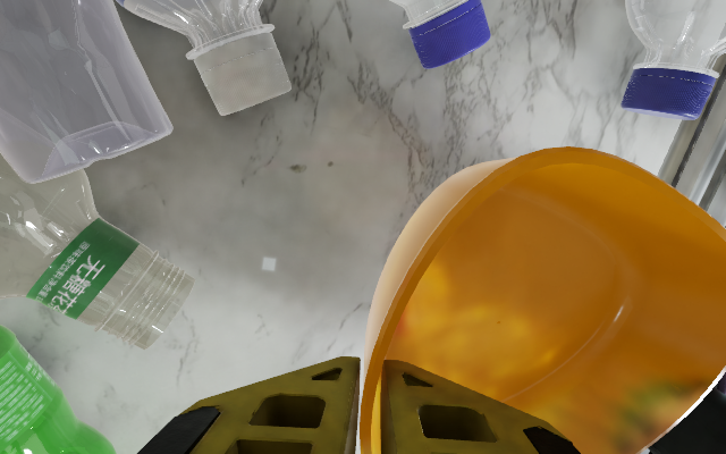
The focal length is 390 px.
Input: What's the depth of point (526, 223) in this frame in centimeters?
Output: 10
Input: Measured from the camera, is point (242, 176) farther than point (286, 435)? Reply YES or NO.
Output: YES.
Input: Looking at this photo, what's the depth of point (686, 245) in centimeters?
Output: 10
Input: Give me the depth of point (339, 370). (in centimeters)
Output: 8
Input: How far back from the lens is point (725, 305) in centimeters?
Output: 10
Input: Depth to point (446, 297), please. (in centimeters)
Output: 11
